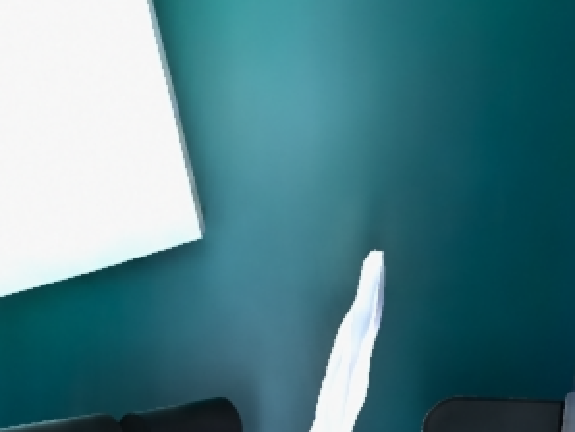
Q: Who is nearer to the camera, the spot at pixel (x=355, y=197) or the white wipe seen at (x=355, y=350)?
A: The white wipe seen at (x=355, y=350) is closest.
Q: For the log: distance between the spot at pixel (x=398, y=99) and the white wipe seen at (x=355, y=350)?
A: I get 65 mm.
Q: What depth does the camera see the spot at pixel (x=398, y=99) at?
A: Somewhere near 223 mm.
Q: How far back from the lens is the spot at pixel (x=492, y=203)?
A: 229 mm from the camera.
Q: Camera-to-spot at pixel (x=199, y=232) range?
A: Around 224 mm.
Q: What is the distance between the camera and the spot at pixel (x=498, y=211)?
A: Its depth is about 229 mm.
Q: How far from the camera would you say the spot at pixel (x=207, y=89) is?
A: It's about 224 mm away.
